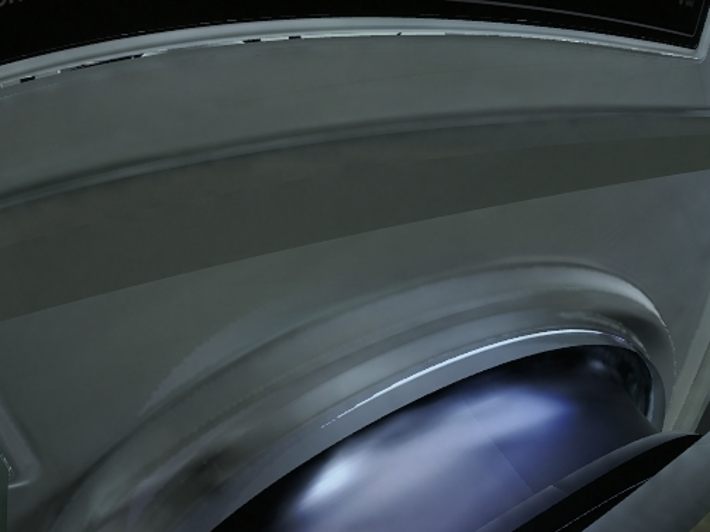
Calculate the distance from the surface at x=431, y=7 to the surface at x=65, y=4.
A: 8 inches
B: 25 inches
C: 14 inches
D: 5 inches
D
The surface at x=0, y=465 closer than 9.3 inches to the lens?
A: Yes
B: No
A
What distance separates the surface at x=431, y=7 from the camera?
A: 2 inches
B: 4 inches
C: 1 inch
D: 6 inches
D
Estimate depth: the surface at x=65, y=4.
A: 5 inches
B: 8 inches
C: 3 inches
A
Which is nearer in depth, the surface at x=35, y=31 or the surface at x=543, y=0?
A: the surface at x=543, y=0
B: the surface at x=35, y=31
B
